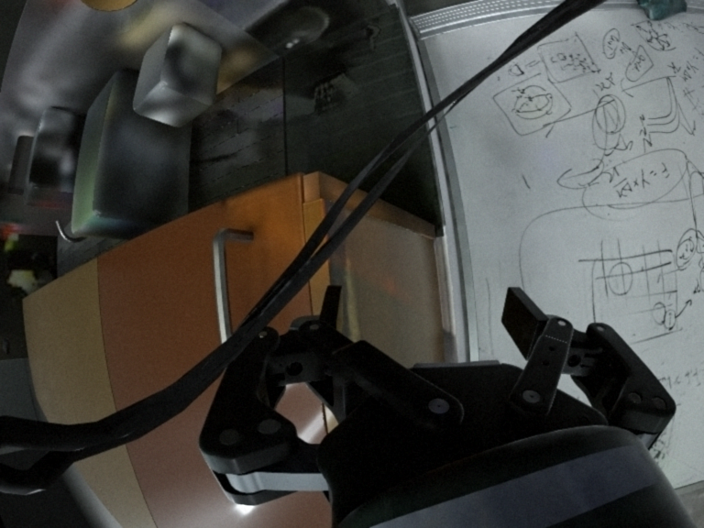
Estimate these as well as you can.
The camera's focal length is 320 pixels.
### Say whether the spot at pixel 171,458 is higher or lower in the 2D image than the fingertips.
Lower

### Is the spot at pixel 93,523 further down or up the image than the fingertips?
Down

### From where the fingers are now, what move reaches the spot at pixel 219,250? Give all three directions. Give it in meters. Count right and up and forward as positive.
[-0.134, 0.011, 0.042]

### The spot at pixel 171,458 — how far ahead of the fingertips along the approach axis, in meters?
0.048

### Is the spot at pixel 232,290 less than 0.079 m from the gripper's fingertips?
Nope

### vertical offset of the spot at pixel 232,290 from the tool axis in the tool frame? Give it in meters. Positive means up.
-0.034

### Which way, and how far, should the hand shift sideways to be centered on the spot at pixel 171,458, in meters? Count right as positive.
-0.281

